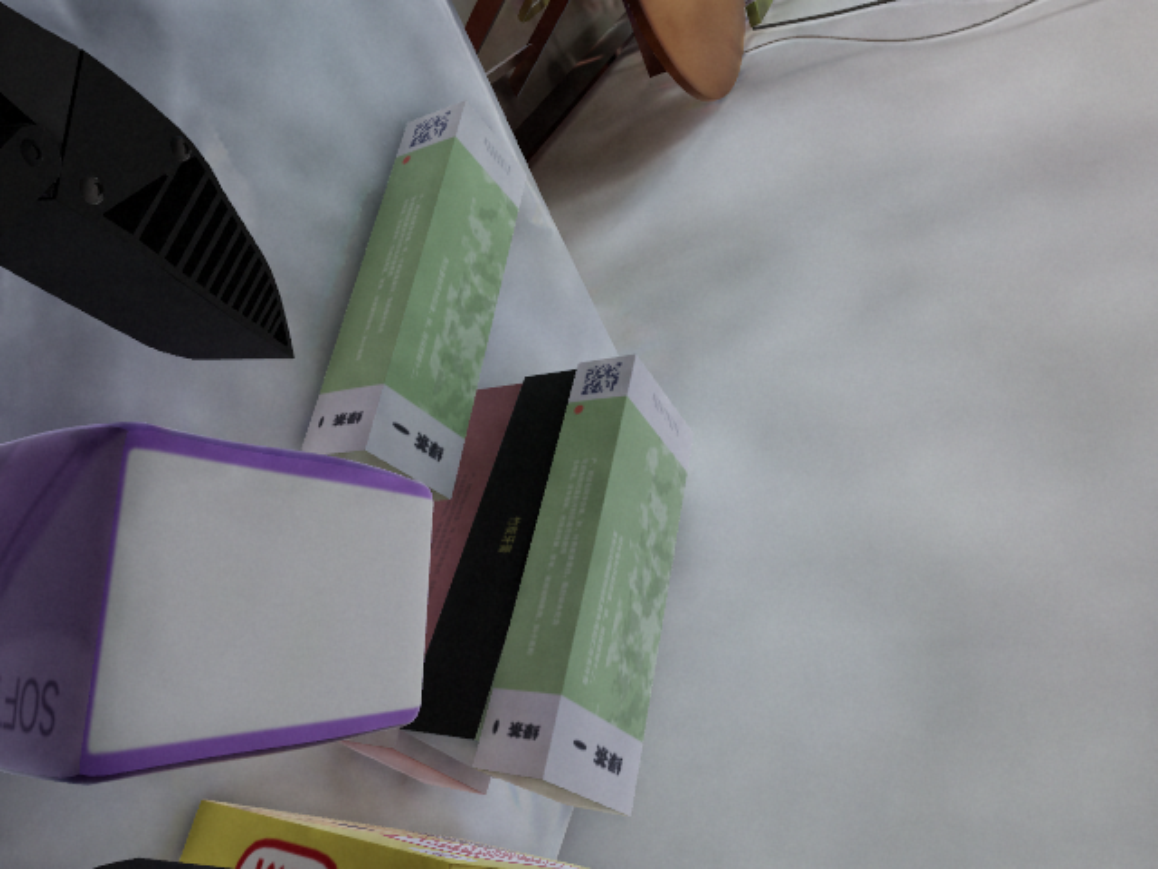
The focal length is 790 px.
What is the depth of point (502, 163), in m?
0.403
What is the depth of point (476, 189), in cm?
38.3
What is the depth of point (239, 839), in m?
0.261
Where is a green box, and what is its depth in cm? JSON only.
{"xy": [543, 744], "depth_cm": 28.1}
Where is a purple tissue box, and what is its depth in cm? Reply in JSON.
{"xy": [312, 582], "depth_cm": 18.3}
